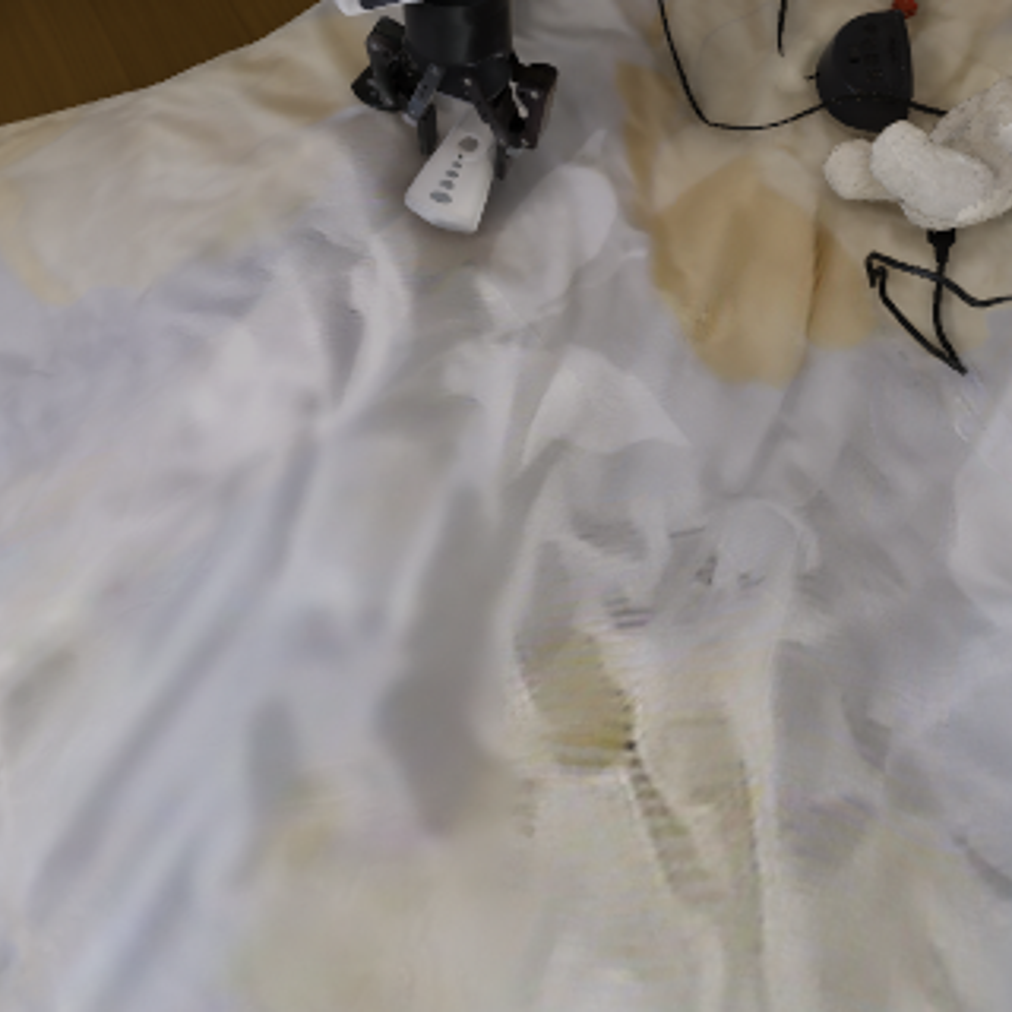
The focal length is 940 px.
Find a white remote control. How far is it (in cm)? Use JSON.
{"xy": [466, 156], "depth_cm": 74.0}
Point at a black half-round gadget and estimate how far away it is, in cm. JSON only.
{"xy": [883, 67], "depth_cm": 74.7}
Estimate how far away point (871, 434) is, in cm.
64.9
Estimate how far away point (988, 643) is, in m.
0.59
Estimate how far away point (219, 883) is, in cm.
56.3
